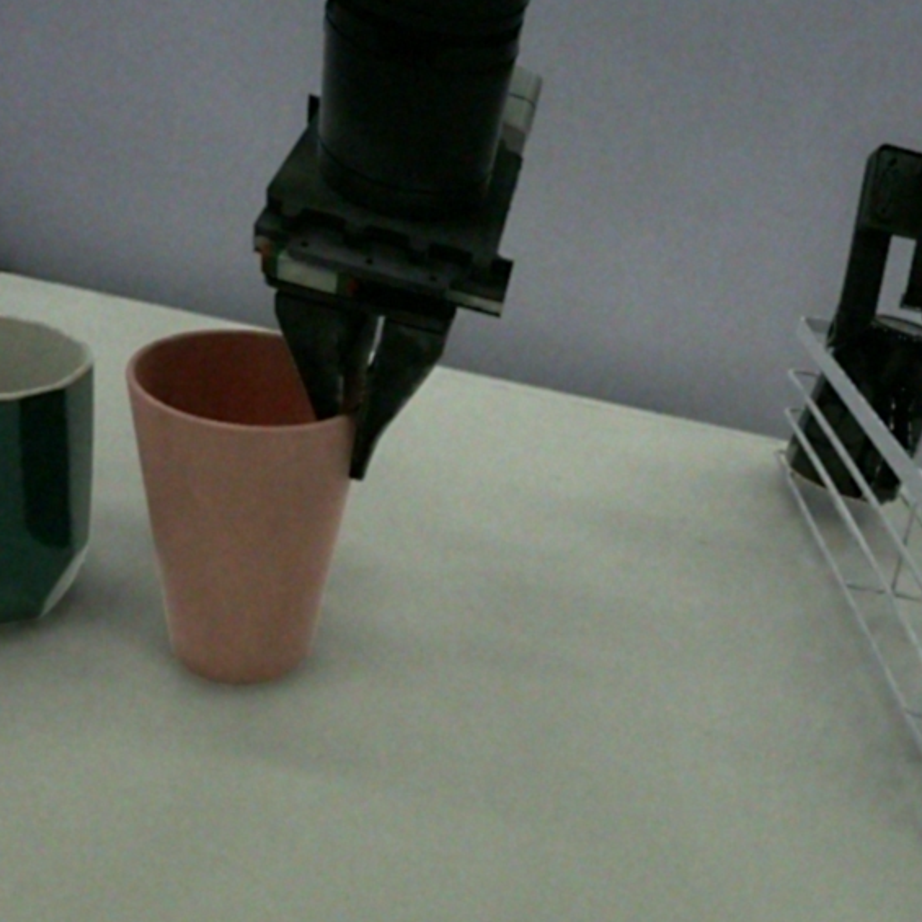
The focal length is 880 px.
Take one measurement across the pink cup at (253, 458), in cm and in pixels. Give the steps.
Actual span ≈ 14.4 cm
Opposite edges: (232, 329), (289, 672)
Apparent span = √((289 − 232)² + (672 − 329)²) = 348 px
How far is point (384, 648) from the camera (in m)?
0.41
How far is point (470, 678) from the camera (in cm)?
40.5
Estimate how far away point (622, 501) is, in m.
0.59
